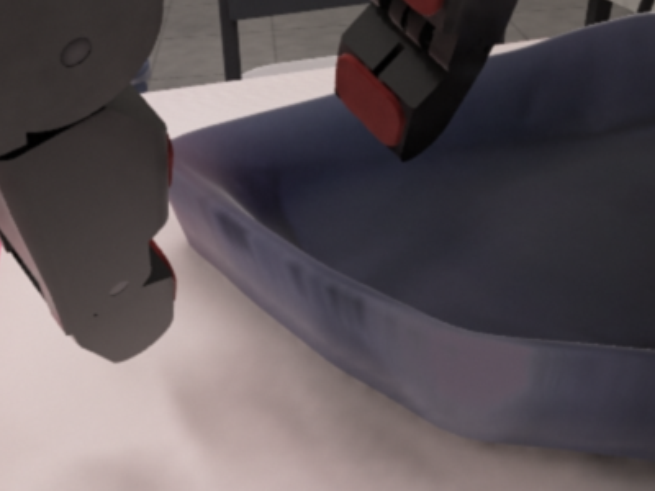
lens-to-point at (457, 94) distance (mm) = 285
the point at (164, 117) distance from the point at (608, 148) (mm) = 277
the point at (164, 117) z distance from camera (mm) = 528
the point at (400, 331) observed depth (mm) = 262
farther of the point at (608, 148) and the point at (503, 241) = point at (608, 148)
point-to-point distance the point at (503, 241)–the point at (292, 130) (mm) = 120
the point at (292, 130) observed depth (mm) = 409
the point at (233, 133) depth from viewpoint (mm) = 394
